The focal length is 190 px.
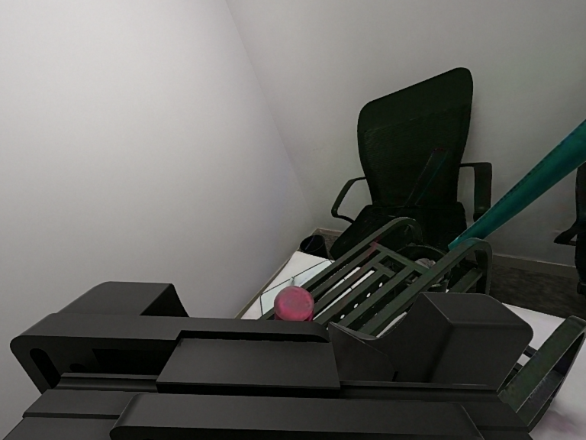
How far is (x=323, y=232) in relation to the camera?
1995 millimetres

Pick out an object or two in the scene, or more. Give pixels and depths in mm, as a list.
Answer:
- dark green utensil rack (366, 308): 194 mm

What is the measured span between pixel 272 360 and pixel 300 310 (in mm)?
75

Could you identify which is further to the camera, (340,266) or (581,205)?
(581,205)

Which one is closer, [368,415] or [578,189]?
[368,415]

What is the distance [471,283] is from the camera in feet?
0.784

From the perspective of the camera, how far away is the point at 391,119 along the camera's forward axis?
953mm

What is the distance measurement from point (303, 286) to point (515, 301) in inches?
51.49

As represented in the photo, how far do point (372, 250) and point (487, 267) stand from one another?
0.134m

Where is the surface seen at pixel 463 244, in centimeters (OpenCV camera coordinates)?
(18.2, 2.6, 20.8)

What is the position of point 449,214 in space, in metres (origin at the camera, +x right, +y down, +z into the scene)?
(0.766, -0.028, 0.956)

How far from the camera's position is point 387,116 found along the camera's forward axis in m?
0.962

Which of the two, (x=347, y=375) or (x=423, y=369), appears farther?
(x=347, y=375)

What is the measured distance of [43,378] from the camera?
0.040 meters

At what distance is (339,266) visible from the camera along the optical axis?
25.4 centimetres

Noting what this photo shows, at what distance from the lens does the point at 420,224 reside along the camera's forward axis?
970 mm

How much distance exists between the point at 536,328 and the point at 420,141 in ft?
2.617

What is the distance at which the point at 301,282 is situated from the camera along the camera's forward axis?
0.605 metres
